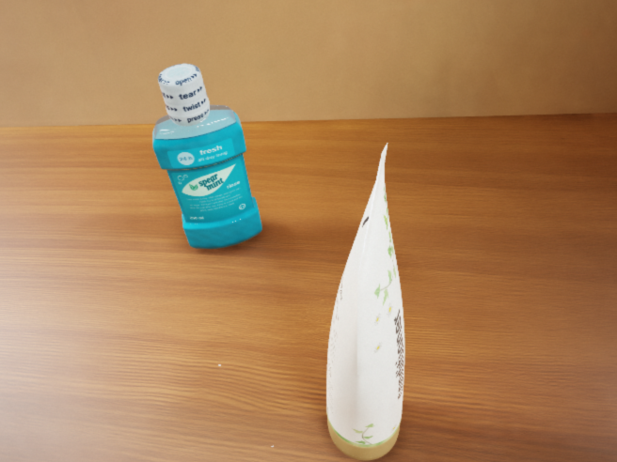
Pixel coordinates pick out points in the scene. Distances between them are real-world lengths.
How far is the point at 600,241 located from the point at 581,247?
0.02 meters

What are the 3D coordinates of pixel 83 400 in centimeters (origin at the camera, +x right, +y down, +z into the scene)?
(-17.4, 13.1, 35.1)

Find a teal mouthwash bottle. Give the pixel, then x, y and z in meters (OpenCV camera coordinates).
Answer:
(214, 186), at (-0.081, -0.039, 0.402)

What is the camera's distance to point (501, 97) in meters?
0.56

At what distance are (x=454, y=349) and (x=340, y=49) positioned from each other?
1.159 feet

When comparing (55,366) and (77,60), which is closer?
(55,366)

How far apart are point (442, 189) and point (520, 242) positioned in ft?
0.32

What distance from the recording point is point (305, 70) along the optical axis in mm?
557

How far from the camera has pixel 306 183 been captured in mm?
515

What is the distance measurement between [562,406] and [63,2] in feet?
2.04

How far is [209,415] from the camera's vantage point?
336 millimetres

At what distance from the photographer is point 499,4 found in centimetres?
48.9

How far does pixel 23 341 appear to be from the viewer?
0.39 metres

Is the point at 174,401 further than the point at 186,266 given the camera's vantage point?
No

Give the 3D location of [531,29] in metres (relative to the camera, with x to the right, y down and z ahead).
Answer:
(0.234, -0.212, 0.505)

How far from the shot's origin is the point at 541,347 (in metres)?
0.36

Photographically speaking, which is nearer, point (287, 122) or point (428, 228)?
point (428, 228)

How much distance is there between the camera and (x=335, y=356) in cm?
22.4
